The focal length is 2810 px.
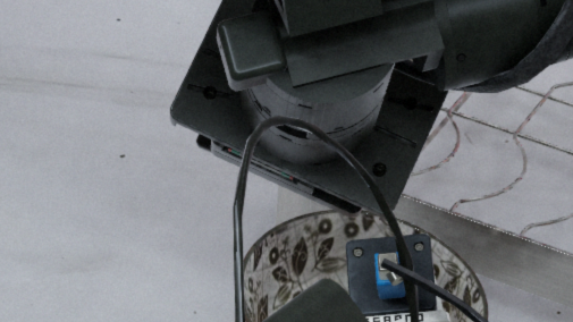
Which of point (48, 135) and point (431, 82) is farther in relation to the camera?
point (48, 135)

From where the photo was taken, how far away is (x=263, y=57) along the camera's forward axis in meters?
1.039

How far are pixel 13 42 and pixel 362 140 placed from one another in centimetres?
47.1

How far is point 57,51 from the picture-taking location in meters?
1.563

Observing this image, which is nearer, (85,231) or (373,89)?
(373,89)

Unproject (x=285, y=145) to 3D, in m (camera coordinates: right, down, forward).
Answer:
(0.000, -0.006, 1.119)

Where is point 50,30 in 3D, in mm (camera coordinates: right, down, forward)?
(-133, -74, 1580)

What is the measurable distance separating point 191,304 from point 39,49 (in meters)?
0.238

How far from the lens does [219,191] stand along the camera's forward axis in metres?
1.466

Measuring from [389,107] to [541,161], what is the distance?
1.204 feet

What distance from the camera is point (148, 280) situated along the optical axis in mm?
1402

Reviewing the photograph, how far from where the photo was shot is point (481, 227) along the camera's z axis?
1339 millimetres

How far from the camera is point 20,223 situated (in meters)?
1.433

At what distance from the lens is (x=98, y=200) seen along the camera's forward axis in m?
1.454

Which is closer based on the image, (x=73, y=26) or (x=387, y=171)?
(x=387, y=171)

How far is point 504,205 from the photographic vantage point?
1470mm

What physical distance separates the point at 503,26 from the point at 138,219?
0.429 meters
